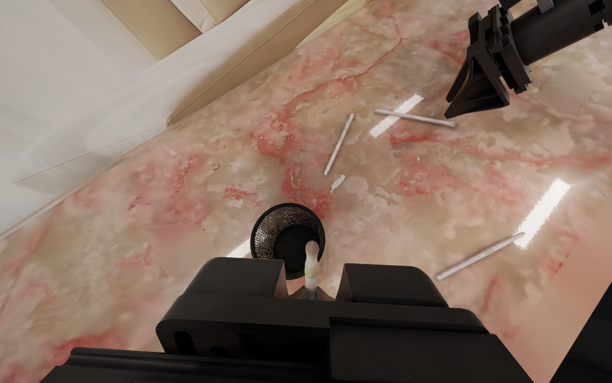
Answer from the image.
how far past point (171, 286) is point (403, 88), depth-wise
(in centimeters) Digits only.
11.7

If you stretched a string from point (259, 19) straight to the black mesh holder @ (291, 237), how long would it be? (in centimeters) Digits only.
43.4

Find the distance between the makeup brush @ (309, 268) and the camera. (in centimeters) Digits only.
12.6

